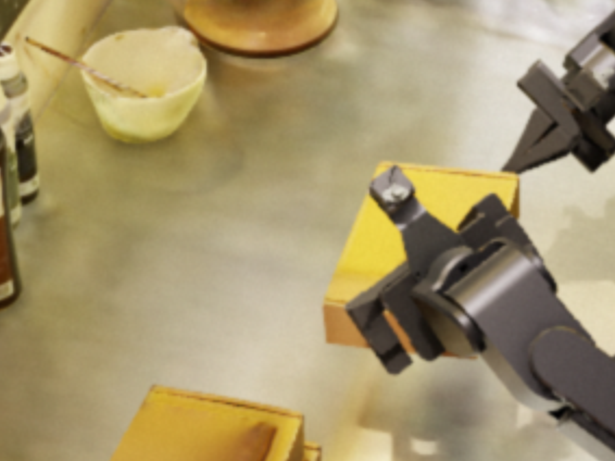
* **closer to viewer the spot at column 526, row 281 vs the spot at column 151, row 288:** the spot at column 526, row 281
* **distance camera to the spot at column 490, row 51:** 2.04 m
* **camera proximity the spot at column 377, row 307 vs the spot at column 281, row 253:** the spot at column 377, row 307
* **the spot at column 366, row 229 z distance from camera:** 1.56 m
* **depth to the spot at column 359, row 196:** 1.85 m
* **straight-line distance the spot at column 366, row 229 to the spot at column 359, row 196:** 0.29 m
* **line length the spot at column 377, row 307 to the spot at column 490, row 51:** 0.70 m
